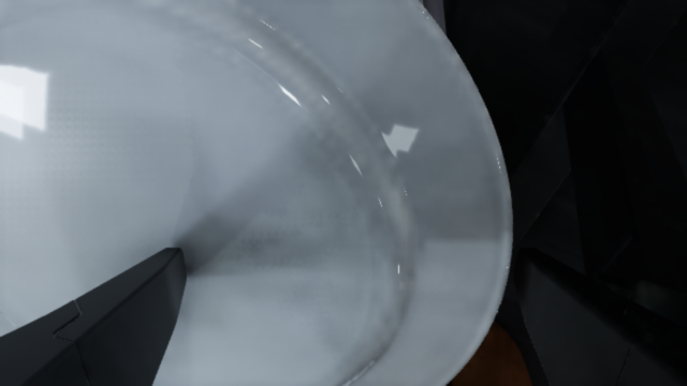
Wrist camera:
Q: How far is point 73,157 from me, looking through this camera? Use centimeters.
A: ~15.0cm.
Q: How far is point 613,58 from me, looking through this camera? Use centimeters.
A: ~72.0cm.
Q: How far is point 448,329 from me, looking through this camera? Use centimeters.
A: ~16.3cm.
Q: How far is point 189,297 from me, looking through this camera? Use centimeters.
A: ~16.8cm.
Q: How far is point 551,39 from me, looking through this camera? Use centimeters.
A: ~81.6cm.
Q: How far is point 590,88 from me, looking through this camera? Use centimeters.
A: ~69.9cm.
